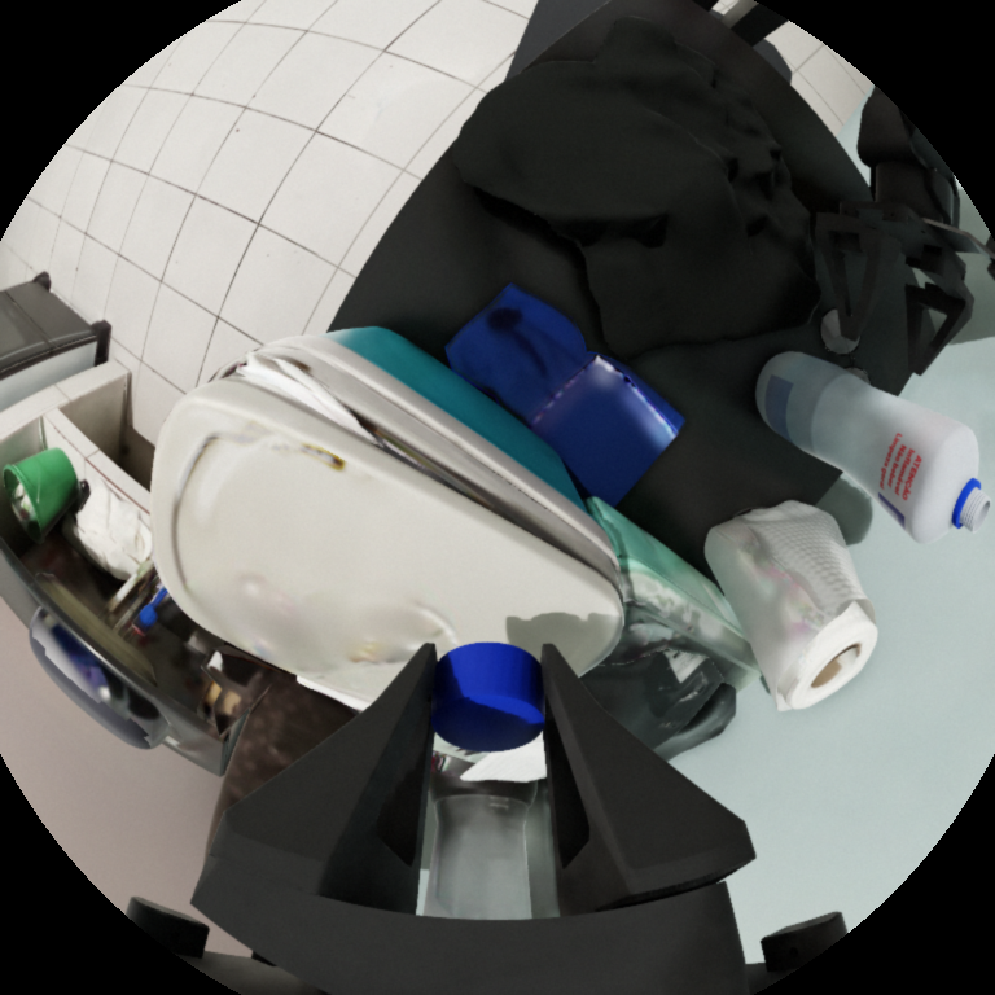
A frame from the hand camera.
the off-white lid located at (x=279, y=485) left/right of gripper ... Left.
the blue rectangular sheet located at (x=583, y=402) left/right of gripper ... Right.
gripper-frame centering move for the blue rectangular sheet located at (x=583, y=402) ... Right: 0.074 meters, up: 0.029 meters.
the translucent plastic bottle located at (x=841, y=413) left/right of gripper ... Right.
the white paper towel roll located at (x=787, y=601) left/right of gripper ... Right.
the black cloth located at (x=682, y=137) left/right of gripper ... Right.
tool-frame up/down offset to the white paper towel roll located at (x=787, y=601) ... Down: 0.091 meters.
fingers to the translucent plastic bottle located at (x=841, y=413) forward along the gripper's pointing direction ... 0.126 meters.
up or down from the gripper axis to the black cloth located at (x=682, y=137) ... Up.
